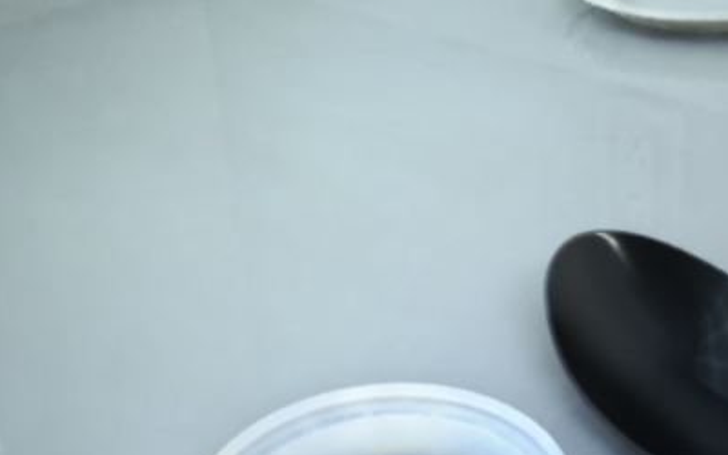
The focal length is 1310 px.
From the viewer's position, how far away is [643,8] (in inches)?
24.68

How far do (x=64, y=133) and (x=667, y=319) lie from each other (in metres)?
0.313

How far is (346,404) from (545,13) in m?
0.379

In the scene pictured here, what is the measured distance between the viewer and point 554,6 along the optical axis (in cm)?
69.6

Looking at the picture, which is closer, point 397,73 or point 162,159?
point 162,159

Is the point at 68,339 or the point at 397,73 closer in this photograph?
the point at 68,339

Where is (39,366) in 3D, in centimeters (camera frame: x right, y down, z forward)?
(-10.3, 4.4, 42.0)

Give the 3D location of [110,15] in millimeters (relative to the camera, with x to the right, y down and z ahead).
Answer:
(-143, -119, 743)

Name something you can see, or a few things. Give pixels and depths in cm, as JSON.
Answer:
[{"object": "black serving spoon", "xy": [643, 372], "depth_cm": 37.5}]

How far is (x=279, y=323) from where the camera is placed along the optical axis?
0.431m

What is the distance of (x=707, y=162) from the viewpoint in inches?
20.08

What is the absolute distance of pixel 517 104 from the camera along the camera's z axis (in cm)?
57.9

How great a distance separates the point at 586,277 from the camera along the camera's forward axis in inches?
15.42

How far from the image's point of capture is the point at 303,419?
0.356 meters

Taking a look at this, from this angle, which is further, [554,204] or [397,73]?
[397,73]

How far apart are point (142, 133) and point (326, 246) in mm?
146

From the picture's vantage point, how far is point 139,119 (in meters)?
0.600

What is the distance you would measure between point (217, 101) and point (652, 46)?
211 millimetres
